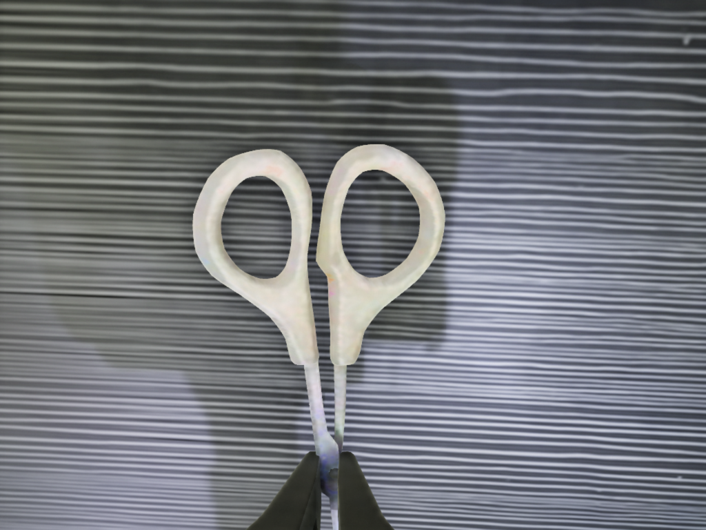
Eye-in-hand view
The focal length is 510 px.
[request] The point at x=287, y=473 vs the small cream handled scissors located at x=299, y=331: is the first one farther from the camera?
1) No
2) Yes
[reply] 2
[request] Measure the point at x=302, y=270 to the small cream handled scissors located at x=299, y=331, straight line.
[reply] 0.5in
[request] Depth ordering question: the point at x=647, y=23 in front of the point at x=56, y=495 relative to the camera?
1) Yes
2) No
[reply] 1
